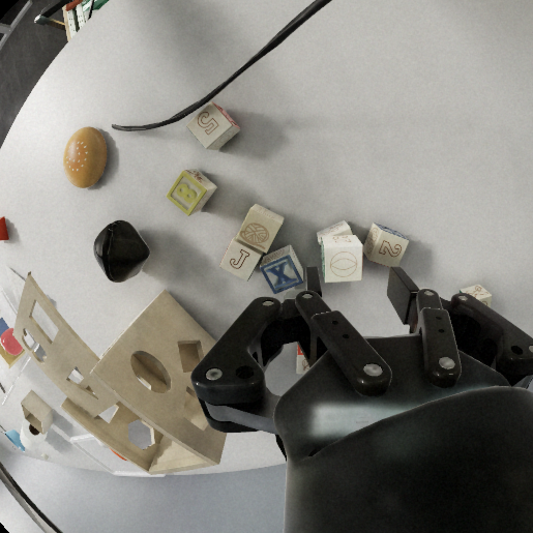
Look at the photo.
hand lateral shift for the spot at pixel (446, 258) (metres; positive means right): 0.13
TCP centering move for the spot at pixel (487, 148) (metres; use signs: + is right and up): (0.17, 0.11)
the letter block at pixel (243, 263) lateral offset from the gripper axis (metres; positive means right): -0.08
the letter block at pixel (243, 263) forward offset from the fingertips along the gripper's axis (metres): 0.06
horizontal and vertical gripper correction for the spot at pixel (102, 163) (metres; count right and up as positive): (-0.25, 0.09)
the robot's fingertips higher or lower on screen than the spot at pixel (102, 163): lower
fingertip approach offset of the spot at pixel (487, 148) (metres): 0.09
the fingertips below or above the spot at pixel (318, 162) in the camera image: below
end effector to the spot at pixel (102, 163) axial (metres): 0.08
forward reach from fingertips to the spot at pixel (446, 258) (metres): 0.09
